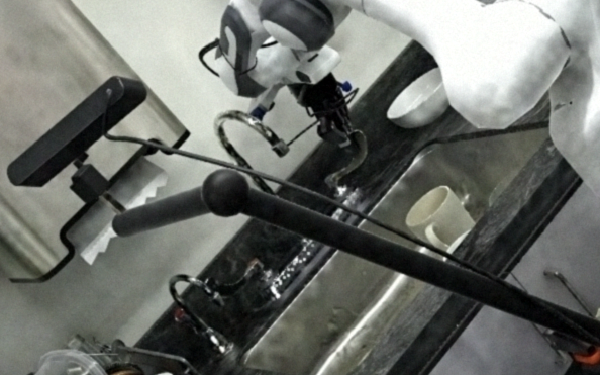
Which one's nearer, pixel (52, 104) or the white bowl seen at (422, 107)?
A: pixel (52, 104)
B: the white bowl seen at (422, 107)
A: pixel (52, 104)
Which one's nearer, pixel (410, 137) or pixel (66, 256)?
A: pixel (66, 256)
B: pixel (410, 137)
A: pixel (66, 256)
Which one's nearer, pixel (209, 125) or pixel (596, 5)?
A: pixel (596, 5)
B: pixel (209, 125)
A: pixel (596, 5)
Which one's nearer, pixel (200, 307) or pixel (454, 337)?
A: pixel (200, 307)
B: pixel (454, 337)
B: pixel (454, 337)
If you measured straight from the white bowl seen at (422, 107) to pixel (410, 137) with a ruler, what would you get?
A: 0.06 m
B: 0.09 m
B: 0.09 m
Kindly provide the distance between pixel (52, 104) and pixel (209, 125).
A: 0.84 m
B: 0.58 m
C: 0.40 m
D: 1.22 m
C: 0.40 m
Roughly how far is pixel (66, 256) from pixel (454, 337) in the actual scene?
A: 0.59 m
B: 2.13 m
C: 1.12 m
A: 0.59 m
